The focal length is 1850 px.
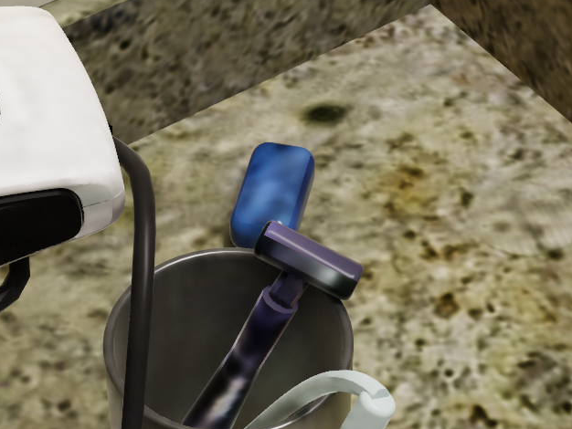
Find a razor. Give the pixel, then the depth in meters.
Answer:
(324, 261), 0.550 meters

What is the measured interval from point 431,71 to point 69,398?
229mm

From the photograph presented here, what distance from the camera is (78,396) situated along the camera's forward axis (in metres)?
0.674

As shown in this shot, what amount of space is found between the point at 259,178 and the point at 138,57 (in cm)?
6.9

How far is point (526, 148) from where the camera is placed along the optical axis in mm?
766

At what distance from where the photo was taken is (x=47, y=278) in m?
0.714

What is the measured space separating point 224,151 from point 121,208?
314 mm

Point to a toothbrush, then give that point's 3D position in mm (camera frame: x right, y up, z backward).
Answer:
(371,416), at (22, -52, -473)

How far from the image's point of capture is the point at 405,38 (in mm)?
814

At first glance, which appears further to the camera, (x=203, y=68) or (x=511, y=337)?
(x=203, y=68)

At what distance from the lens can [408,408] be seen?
671 mm

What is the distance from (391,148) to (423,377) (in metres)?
0.122

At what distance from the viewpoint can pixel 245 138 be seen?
2.523 feet

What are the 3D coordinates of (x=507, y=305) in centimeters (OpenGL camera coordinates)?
(8.5, -3.5, -70.6)

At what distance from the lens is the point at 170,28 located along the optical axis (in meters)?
0.738

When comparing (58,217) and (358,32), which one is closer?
(58,217)

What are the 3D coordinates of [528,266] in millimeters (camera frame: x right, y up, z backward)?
(94, -20, -720)

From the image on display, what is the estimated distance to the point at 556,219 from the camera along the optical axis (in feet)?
2.420

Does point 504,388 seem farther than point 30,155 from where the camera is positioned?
Yes
